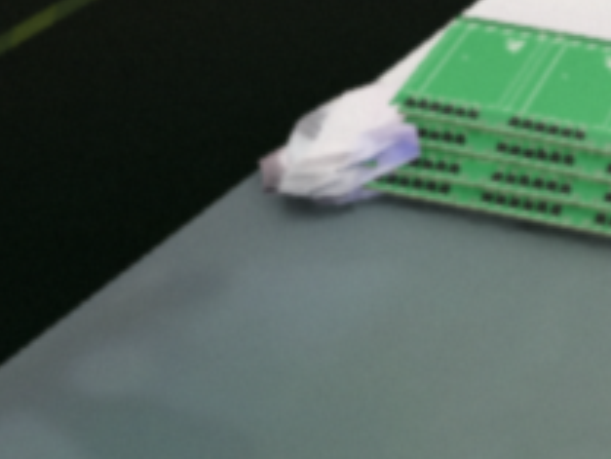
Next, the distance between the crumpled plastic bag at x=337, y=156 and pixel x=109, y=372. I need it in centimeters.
Roughly 11.9 centimetres.
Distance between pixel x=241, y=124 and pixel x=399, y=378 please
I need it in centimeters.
Looks like 159.1 centimetres.
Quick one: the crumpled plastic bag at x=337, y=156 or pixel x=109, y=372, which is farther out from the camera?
Looks like the crumpled plastic bag at x=337, y=156.
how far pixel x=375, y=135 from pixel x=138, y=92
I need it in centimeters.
159.1 centimetres
